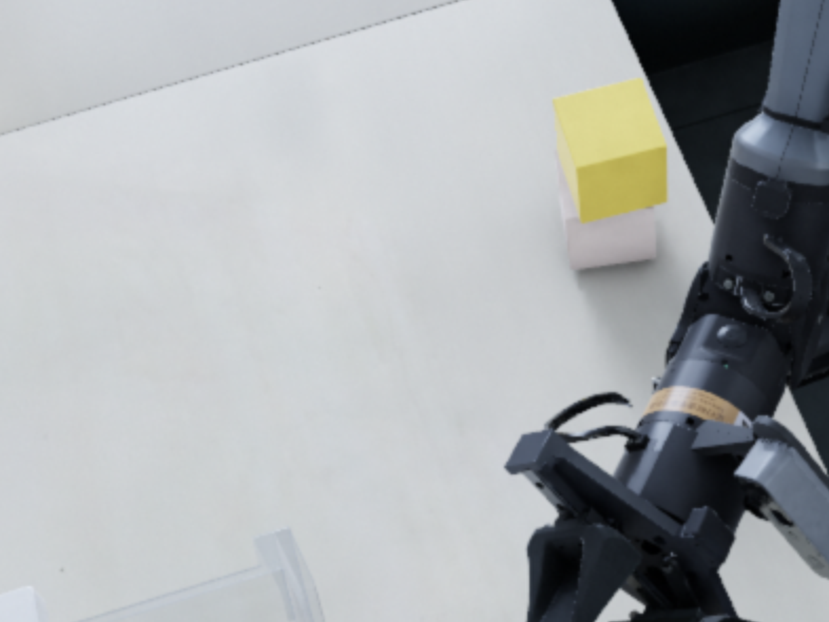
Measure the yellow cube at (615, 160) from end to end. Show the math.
True size ≈ 8.3 cm
Edges: (597, 87), (628, 212)
Apparent size = √((628 - 597)² + (212 - 87)²) = 129 px
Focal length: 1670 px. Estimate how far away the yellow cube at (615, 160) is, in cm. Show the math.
Distance from the camera = focal length × true size / apparent size = 1670 × 8.3 / 129 = 107.4 cm
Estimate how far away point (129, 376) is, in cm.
113.1
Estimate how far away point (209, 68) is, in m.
1.261
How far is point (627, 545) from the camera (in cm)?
71.2
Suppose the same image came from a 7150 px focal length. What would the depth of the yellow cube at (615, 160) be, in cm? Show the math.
Distance from the camera = focal length × true size / apparent size = 7150 × 8.3 / 129 = 460.0 cm
